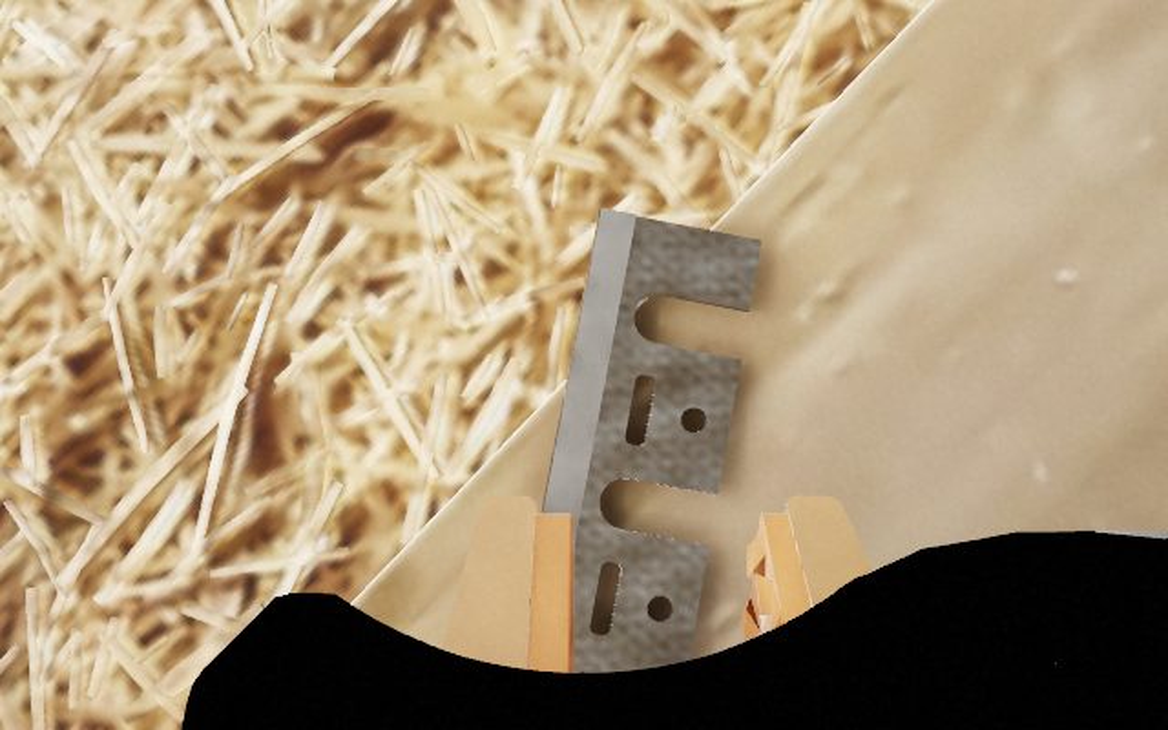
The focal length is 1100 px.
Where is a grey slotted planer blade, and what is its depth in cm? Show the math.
Location: (683, 252)
Endpoints: (555, 434), (722, 463)
Size in pixels = √((722 - 555)² + (463 - 434)²) = 169 px
Actual size ≈ 2.5 cm
Distance = focal length · actual size / size in pixels = 1100 · 2.5 / 169 = 16.3 cm
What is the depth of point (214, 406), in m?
0.23
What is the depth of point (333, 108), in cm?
23.4
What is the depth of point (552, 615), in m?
0.08
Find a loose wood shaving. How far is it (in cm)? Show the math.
Location: (52, 125)
Endpoints: (36, 151), (105, 47)
Size in pixels = √((105 - 36)² + (151 - 47)²) = 125 px
Actual size ≈ 2.6 cm
Distance = focal length · actual size / size in pixels = 1100 · 2.6 / 125 = 22.9 cm
